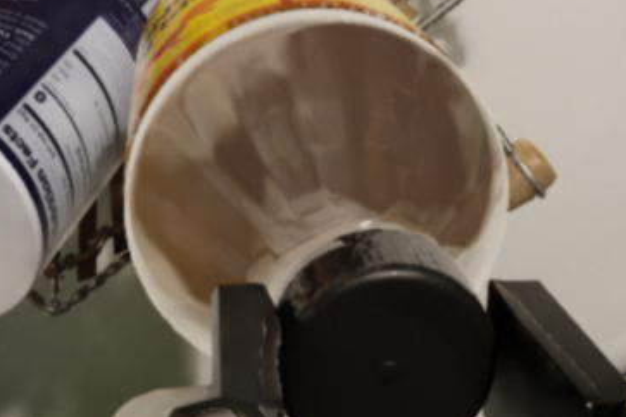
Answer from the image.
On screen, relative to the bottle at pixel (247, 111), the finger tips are lower.
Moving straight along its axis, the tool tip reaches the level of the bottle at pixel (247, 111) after 0.029 m.
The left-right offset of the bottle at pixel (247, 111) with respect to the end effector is 0.016 m to the left.
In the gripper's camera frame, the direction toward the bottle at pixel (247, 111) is up.
